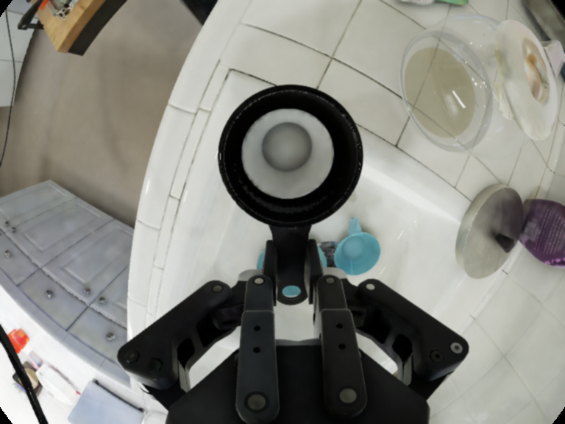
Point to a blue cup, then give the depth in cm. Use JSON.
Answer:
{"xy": [350, 255], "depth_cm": 50.6}

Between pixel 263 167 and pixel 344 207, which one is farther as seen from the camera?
pixel 344 207

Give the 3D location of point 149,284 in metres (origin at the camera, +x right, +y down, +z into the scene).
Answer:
(-0.206, 0.112, 0.315)

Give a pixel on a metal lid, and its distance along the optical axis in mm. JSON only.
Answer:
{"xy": [499, 204], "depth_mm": 242}

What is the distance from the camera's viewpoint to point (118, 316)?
0.67 m

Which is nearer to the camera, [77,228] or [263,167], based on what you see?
[263,167]

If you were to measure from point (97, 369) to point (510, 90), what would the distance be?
0.96m

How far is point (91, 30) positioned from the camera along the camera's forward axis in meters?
0.28

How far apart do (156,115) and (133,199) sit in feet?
1.67

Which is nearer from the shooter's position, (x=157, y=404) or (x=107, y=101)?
(x=157, y=404)

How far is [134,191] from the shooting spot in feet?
3.96

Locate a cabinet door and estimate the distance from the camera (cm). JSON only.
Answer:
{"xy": [43, 199], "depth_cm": 89.5}

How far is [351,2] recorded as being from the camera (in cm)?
19.2

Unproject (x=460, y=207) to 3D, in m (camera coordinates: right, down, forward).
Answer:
(0.251, -0.006, 0.269)

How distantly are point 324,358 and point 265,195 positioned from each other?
0.12 m

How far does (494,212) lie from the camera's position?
24.6 cm

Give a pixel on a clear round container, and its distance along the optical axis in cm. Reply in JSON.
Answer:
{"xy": [493, 88], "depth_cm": 10.7}

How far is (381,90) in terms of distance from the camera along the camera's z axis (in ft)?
0.74

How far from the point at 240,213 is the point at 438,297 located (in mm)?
415

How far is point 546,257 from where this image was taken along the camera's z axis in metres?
0.20

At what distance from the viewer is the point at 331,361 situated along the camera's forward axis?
2.42 inches
